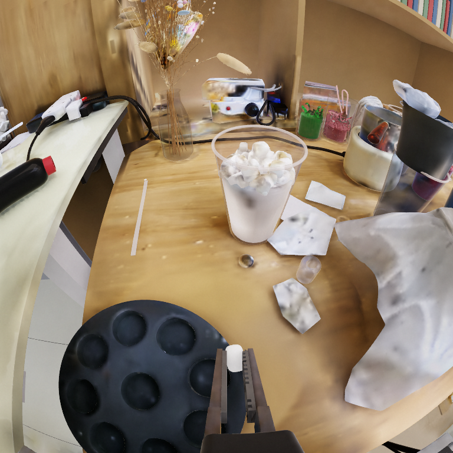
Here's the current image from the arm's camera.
Please report the distance between the fingertips and the dark grey tapered container seen at [419, 130].
Answer:
28.3 cm
Relative to the gripper, how far over to the left or right is the dried flower vase seen at [167, 47]?
Answer:
left: 9.3 cm
Along the line the hand is pointing, how far ahead of the fingertips does the dried flower vase seen at [167, 47] lie?
Answer:
14.8 cm
Fingertips to the flat mottled shard seen at [305, 314], what's the distance?
Answer:
10.1 cm
